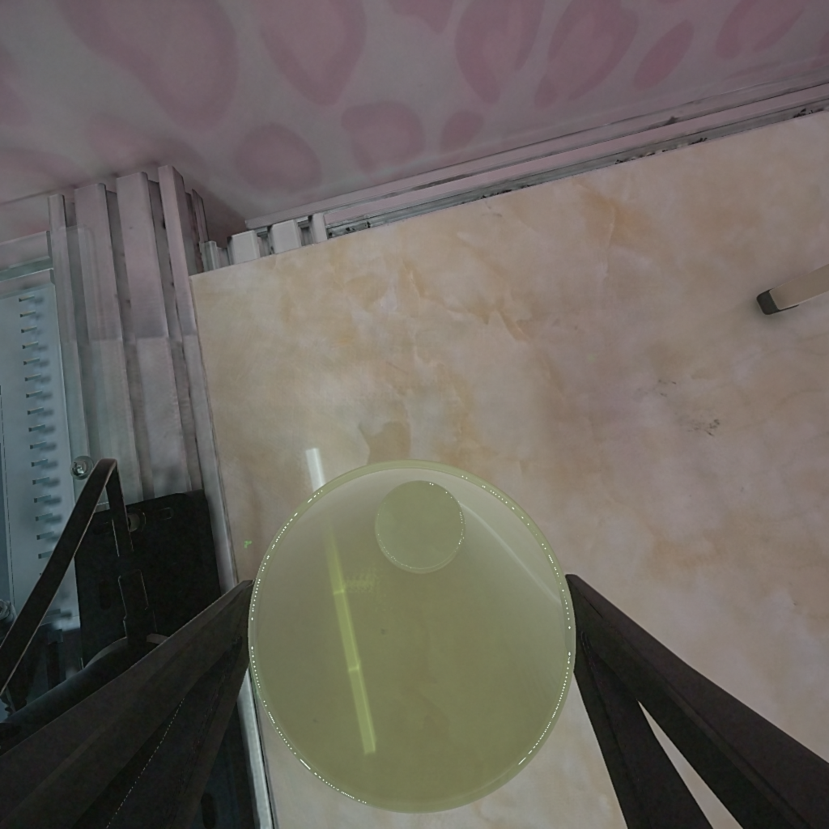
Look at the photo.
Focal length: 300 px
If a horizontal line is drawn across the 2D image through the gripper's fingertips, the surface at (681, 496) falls above it.
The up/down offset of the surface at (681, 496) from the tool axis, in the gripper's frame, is 2 cm down.
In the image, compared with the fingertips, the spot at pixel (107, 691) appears lower.
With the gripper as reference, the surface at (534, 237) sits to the right.
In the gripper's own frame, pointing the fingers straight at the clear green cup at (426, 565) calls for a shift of 1 cm to the right and 5 cm down.
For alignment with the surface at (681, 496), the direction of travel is right.
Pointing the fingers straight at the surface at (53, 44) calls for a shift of 17 cm to the left and 20 cm up.
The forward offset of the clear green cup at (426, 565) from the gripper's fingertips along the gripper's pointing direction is 6 cm.
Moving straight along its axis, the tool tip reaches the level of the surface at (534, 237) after 15 cm.
